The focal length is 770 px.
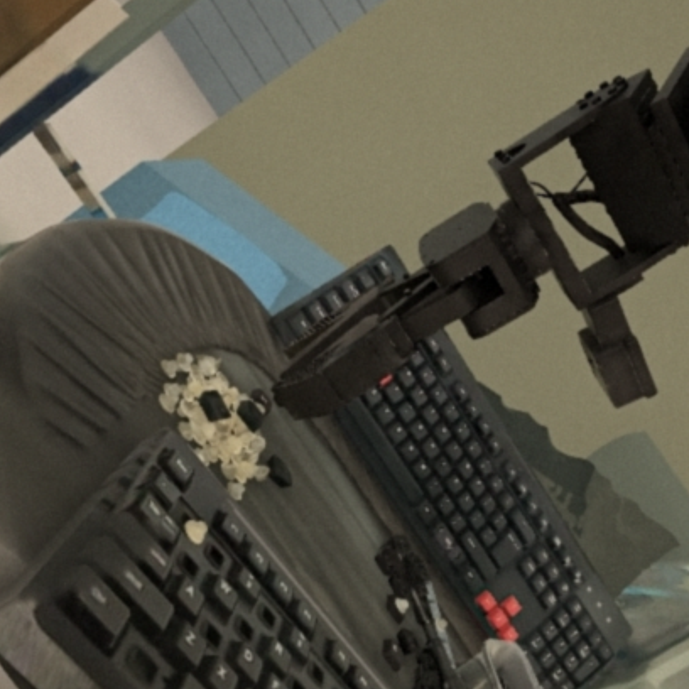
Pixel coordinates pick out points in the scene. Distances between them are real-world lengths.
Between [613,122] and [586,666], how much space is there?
0.502m

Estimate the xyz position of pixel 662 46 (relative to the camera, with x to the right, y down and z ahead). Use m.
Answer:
(0.430, -0.401, 1.032)

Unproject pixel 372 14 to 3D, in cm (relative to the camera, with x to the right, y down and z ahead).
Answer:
(4.0, -44.6, 107.6)

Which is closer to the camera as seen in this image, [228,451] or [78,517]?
[78,517]

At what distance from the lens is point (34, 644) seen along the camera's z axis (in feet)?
0.773

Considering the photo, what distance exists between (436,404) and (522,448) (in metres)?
0.191

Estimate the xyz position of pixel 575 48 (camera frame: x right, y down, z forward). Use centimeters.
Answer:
(31.4, -40.1, 104.9)

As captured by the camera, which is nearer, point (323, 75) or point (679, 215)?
point (679, 215)

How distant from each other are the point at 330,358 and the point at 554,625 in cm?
39.3

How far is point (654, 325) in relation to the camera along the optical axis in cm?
112.0

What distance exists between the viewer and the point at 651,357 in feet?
3.712

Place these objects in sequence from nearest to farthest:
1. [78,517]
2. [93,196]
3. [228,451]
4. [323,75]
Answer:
[78,517], [228,451], [93,196], [323,75]

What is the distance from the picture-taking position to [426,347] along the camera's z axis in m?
0.661

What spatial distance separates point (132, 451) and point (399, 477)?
0.315 m

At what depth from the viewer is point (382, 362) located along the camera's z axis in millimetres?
442

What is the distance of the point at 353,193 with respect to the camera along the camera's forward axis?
44.72 inches

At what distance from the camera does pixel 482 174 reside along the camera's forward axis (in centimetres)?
110.4

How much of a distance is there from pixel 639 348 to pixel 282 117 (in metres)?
0.789

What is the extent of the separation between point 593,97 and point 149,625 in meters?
0.359

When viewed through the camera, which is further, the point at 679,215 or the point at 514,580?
the point at 514,580

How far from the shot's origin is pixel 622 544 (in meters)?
0.825

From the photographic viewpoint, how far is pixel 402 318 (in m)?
0.448

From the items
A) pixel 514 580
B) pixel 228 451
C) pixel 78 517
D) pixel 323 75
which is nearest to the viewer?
pixel 78 517
